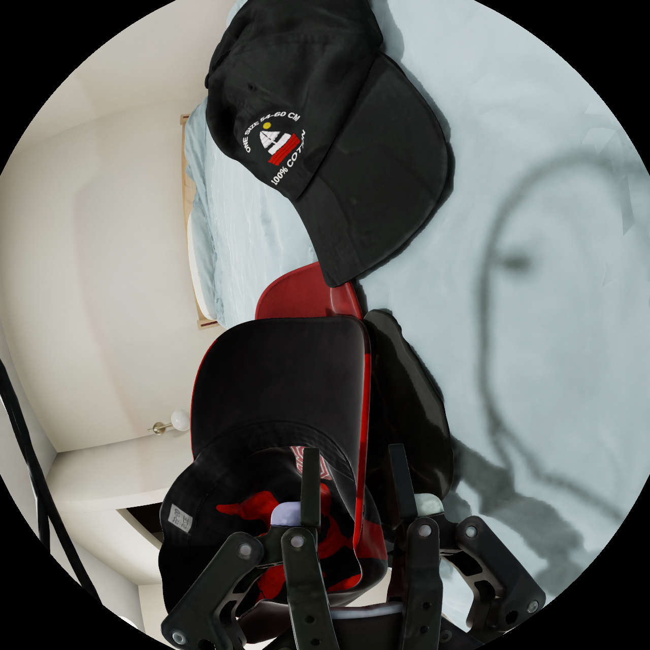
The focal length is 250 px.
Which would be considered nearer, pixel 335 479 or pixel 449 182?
pixel 449 182

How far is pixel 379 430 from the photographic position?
16.5cm

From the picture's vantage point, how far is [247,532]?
0.168m

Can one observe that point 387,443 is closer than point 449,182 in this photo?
No

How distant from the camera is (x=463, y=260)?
86 millimetres

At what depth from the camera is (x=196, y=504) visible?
14.6 cm

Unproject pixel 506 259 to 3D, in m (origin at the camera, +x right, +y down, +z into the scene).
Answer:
(0.062, -0.022, 0.066)

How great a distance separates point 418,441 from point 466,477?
37 millimetres

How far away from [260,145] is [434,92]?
0.391 ft

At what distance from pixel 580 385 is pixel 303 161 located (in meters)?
0.185

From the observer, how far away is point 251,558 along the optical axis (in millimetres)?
54

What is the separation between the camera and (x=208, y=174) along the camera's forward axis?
91.9cm

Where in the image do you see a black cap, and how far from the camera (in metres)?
[324,120], 0.109 metres

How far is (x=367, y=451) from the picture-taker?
0.184m

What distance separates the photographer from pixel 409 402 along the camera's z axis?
126mm

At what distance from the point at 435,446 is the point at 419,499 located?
0.038 meters

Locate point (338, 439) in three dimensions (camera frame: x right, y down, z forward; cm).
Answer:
(0.9, 7.3, 14.5)

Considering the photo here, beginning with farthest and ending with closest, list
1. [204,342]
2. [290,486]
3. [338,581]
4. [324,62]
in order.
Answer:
[204,342] > [290,486] > [338,581] > [324,62]
